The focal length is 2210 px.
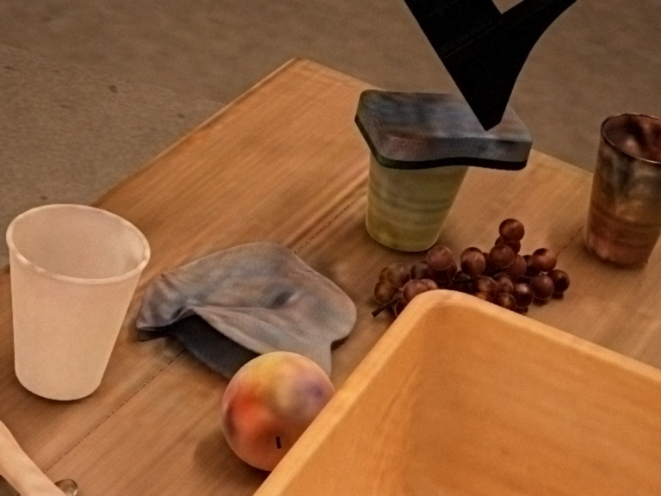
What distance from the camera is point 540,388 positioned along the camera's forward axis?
132.6cm

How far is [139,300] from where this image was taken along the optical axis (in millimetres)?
1490

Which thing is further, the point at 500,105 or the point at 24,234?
the point at 500,105

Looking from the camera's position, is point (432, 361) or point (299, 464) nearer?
point (299, 464)

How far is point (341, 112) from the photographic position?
5.830ft

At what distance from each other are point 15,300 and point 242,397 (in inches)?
6.04

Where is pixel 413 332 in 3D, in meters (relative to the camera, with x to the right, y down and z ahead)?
(0.049, 0.050, 1.298)

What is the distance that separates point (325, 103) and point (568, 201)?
8.46 inches

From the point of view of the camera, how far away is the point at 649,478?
1.317 metres

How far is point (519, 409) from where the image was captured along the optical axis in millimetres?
1336

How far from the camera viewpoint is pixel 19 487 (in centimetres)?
126.2

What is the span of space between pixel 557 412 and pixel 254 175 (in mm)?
418

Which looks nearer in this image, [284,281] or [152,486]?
[152,486]

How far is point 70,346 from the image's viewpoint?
1.347 metres

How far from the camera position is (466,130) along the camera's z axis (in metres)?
1.556

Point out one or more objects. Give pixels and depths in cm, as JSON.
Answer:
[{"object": "blue grey cloth", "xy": [249, 285], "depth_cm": 151.7}, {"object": "dark red grapes", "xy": [496, 275], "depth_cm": 157.7}, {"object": "white container", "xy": [58, 305], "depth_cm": 132.6}]

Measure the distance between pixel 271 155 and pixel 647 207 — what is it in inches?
11.47

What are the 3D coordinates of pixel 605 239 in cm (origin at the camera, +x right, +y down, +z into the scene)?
(20.5, -0.6, 164.5)
